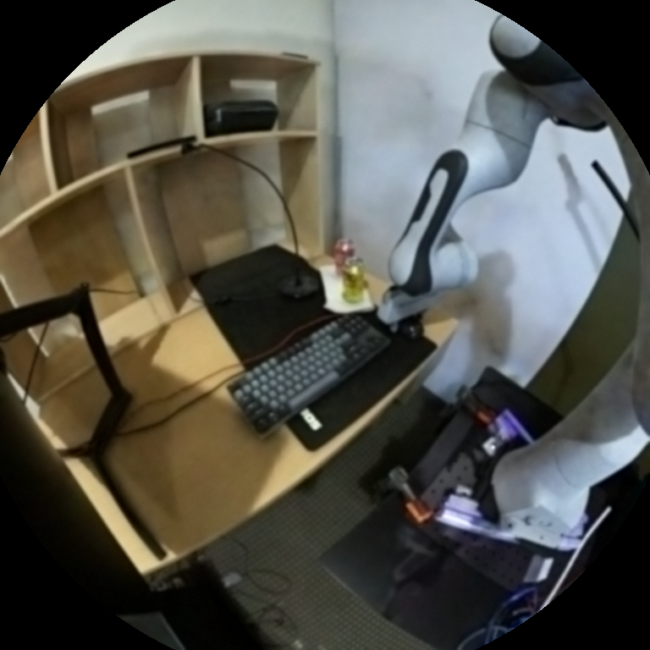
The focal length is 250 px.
Depth reading at the monitor at (117, 404) (millimeters)? Leave out the unit.
393
depth of the black gooseneck lamp at (301, 288)
I need it in millimeters. Leave out the unit.
736
What is the distance between the camera and the black desk mat at (388, 366) (millimeters)? Leave out the unit.
528
depth of the surface at (375, 289)
I need it in millimeters. Leave out the unit.
775
Depth of the surface at (583, 234) from the viewer (millimeters)? Leave out the unit.
430
how far away is the surface at (477, 94) from the camera in this shot
I need it in millimeters. Leave out the unit.
179
